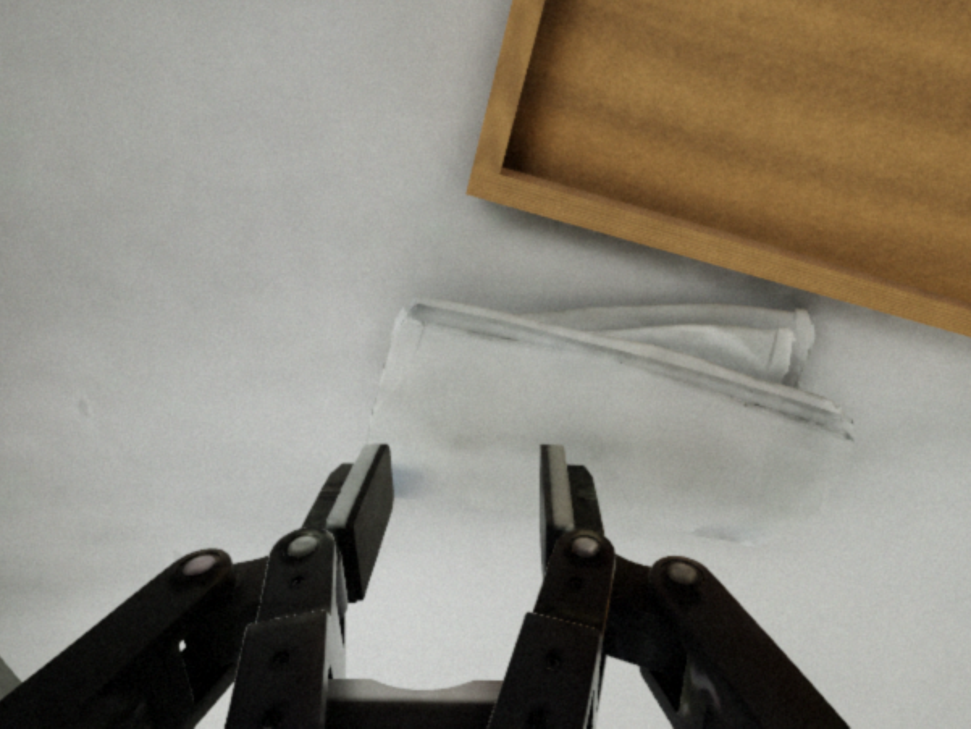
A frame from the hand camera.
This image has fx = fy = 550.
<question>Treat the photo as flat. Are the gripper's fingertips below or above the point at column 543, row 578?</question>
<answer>In the photo, the gripper's fingertips are above the point at column 543, row 578.</answer>
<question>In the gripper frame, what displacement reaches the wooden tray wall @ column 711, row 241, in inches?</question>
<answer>It's 2.9 in right, 2.4 in up and 1.2 in forward in the gripper's frame.</answer>
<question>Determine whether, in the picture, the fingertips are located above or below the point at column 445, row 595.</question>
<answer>The fingertips appear above the point at column 445, row 595 in the picture.</answer>
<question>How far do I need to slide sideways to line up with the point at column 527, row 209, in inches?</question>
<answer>Approximately 0.7 in right.</answer>
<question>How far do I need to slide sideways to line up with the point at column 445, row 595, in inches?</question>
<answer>Approximately 0.7 in left.</answer>
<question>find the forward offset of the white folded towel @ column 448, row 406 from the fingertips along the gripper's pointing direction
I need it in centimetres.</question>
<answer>2.2 cm from the fingertips.</answer>
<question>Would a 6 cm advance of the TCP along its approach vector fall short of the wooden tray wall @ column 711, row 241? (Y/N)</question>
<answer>N</answer>
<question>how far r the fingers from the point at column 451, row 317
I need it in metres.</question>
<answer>roughly 0.045 m</answer>
